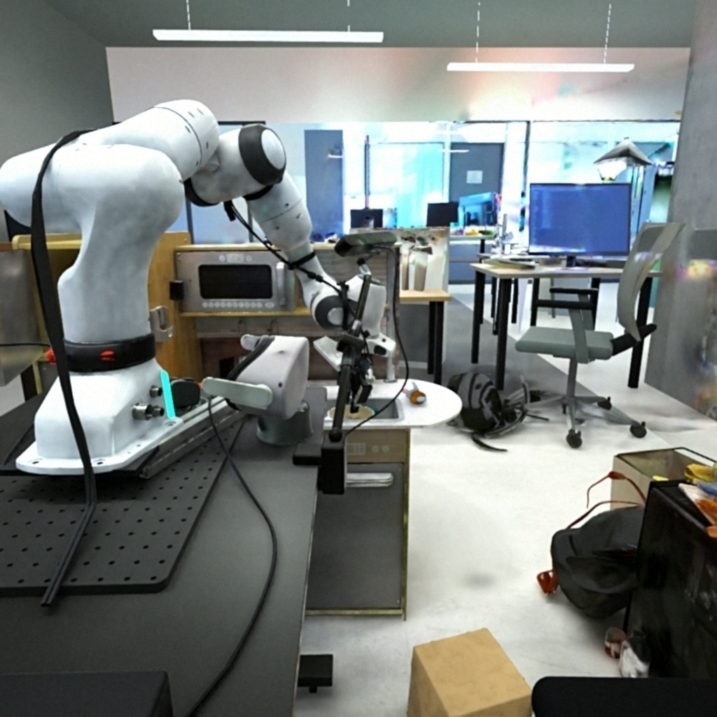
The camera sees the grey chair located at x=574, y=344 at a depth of 2.49 m.
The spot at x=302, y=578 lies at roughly 0.52 m from the camera.
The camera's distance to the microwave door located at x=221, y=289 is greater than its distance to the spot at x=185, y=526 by 0.83 m.
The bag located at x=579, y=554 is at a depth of 1.41 m.
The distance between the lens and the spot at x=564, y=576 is 1.42 m.
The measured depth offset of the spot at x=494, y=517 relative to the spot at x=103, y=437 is 1.26 m.
